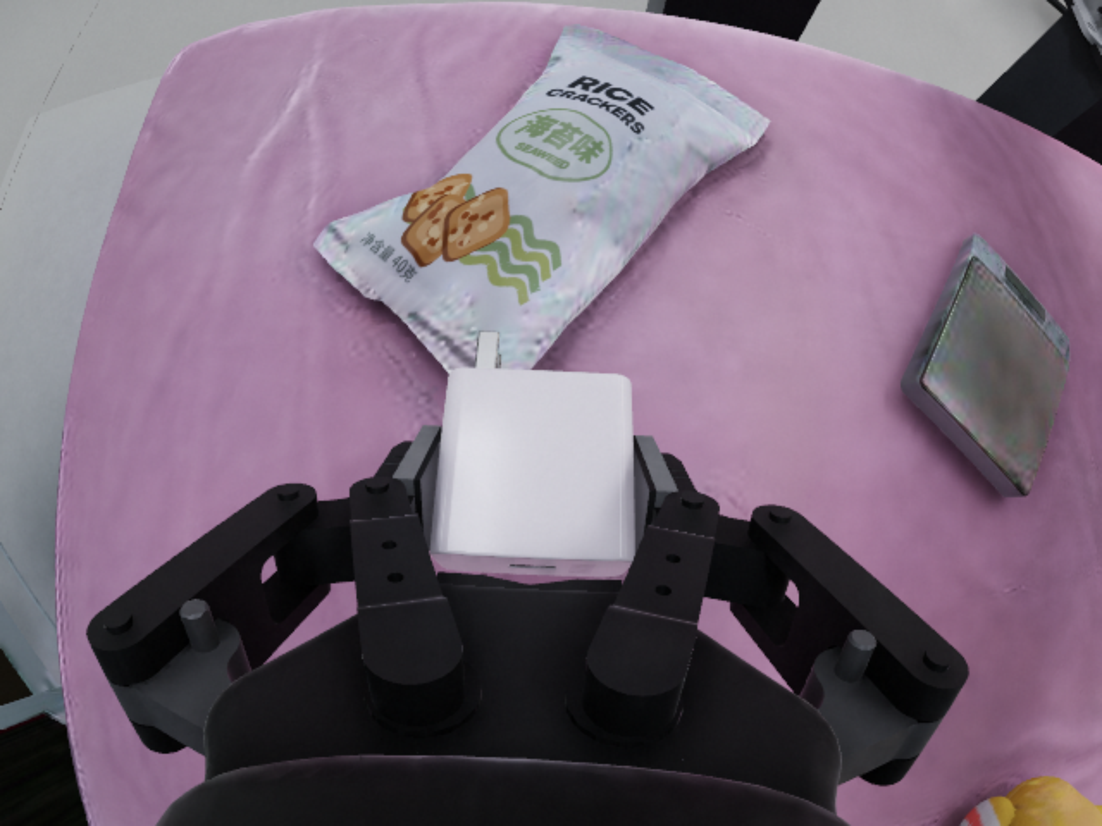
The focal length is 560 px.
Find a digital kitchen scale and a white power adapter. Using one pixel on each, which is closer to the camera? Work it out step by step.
Digital kitchen scale: at (987, 357), depth ≈ 23.4 cm
White power adapter: at (529, 496), depth ≈ 13.5 cm
Compare the depths: 13.5 < 23.4
Closer to the camera: white power adapter
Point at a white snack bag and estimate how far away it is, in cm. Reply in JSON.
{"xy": [617, 184], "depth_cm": 22.0}
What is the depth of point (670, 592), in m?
0.078
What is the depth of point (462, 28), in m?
0.273
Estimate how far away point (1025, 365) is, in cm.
23.5
